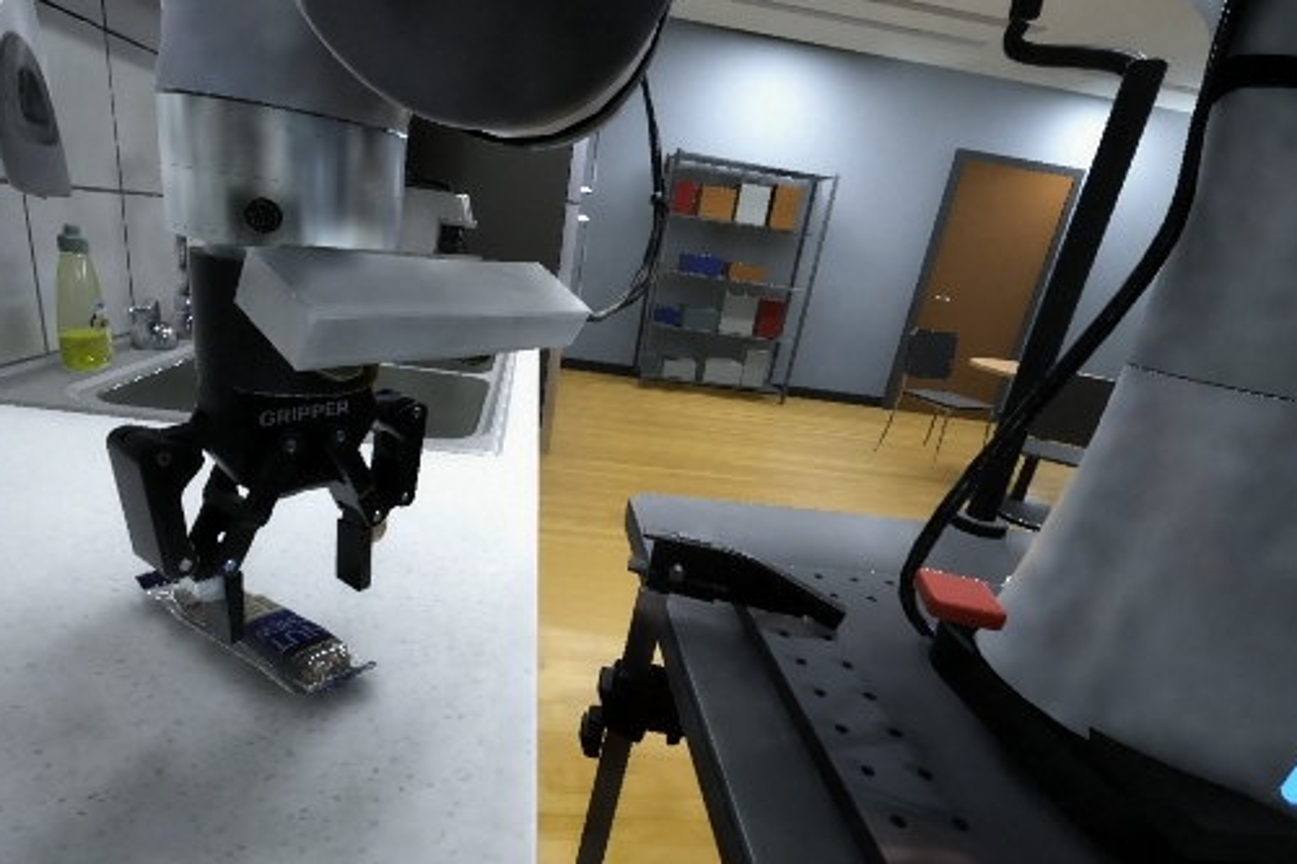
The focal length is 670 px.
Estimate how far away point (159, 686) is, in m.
0.333
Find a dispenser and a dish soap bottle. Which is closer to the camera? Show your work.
Dispenser: at (29, 159), depth ≈ 64.8 cm
Dish soap bottle: at (76, 351), depth ≈ 78.0 cm
Depths: 64.8 < 78.0
Closer: dispenser
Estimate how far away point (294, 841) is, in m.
0.263
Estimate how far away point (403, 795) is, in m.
0.291
